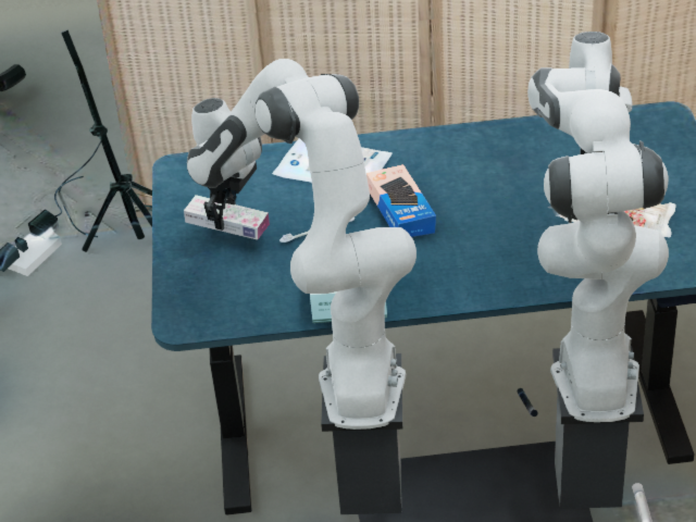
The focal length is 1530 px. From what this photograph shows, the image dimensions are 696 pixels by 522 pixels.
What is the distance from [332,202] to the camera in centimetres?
302.5

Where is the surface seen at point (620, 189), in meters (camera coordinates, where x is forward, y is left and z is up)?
(2.721, -0.483, 0.126)

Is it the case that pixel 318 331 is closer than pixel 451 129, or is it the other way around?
pixel 318 331

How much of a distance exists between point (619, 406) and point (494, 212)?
72.1cm

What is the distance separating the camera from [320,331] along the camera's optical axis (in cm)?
346.9

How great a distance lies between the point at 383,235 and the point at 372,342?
0.817ft

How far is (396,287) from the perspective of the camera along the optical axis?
3.548 metres

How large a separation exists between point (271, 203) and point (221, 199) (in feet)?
0.736

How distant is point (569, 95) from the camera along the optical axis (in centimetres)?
291.7

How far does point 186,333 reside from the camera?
3.475 m

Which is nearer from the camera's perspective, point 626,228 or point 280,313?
point 626,228

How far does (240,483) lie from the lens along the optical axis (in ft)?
13.155

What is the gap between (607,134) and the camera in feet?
9.053

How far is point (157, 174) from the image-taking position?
3.928 meters

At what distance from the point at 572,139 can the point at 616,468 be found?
93.7 centimetres

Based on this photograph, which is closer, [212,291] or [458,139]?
[212,291]

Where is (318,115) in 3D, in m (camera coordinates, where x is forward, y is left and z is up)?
(3.039, 0.059, 0.288)

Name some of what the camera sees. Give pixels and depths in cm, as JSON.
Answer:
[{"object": "floral toothpaste box", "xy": [245, 227], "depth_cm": 363.6}]
